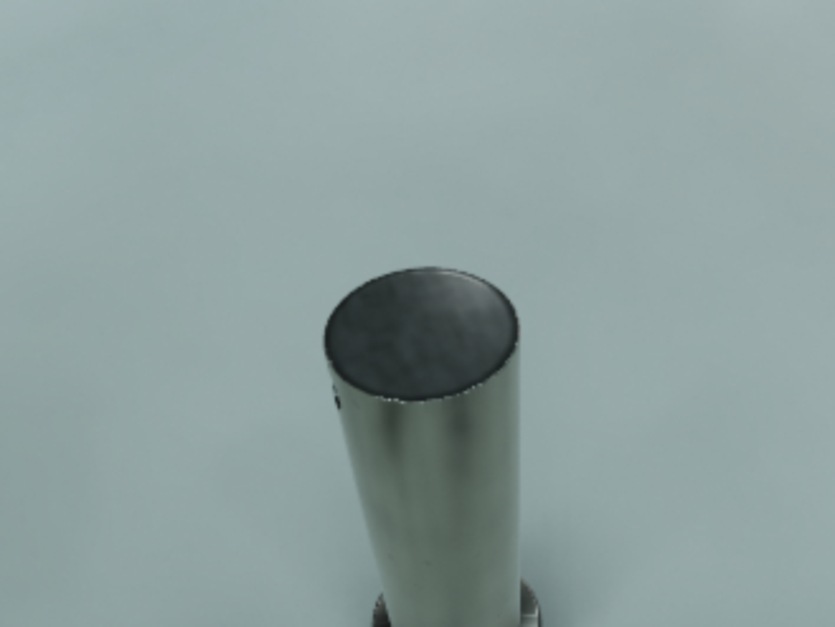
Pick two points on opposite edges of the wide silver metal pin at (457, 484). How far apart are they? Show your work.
Real size: about 1.8 cm
Endpoints: (355, 492), (520, 480)
Apparent size = sqrt((520 - 355)^2 + (492 - 480)^2) = 165 px
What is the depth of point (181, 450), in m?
0.152
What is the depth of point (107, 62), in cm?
28.6
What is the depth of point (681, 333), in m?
0.178
